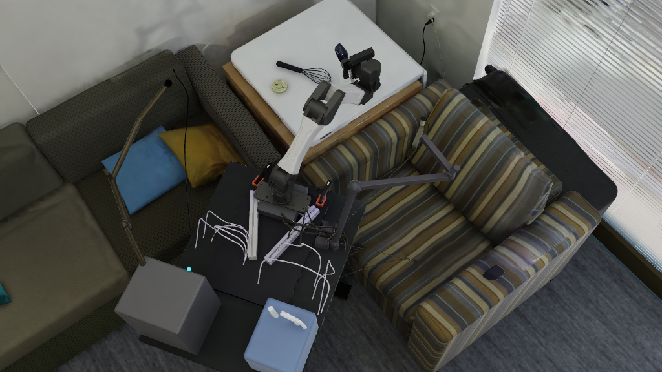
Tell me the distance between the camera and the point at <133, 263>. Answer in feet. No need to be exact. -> Close to 8ft.
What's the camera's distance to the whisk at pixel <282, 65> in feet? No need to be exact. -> Somewhere near 8ft.
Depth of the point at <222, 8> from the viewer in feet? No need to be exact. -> Estimated at 9ft.
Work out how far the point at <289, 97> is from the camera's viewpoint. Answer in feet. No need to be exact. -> 8ft, roughly.
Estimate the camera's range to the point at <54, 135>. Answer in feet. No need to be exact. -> Its depth is about 8ft.
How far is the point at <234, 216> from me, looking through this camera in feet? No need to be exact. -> It's roughly 7ft from the lens.
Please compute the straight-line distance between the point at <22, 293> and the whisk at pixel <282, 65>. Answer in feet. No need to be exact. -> They're about 5ft apart.
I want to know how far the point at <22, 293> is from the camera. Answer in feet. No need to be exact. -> 8ft from the camera.
